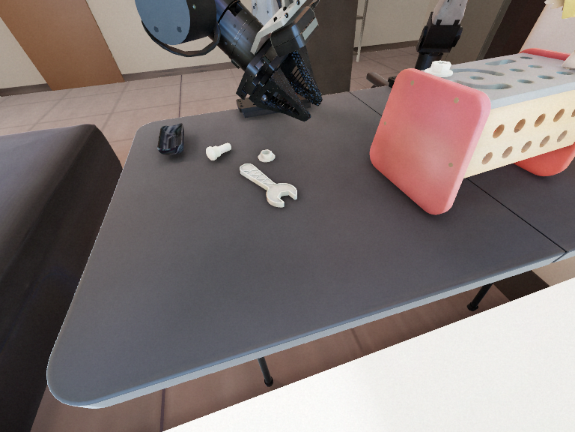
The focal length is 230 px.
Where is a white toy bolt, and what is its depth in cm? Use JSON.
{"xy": [215, 151], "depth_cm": 45.2}
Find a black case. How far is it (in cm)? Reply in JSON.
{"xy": [175, 142], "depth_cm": 51.9}
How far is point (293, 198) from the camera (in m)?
0.380
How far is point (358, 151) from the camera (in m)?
0.473
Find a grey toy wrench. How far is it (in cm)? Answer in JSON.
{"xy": [252, 174], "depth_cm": 41.6}
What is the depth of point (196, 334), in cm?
24.2
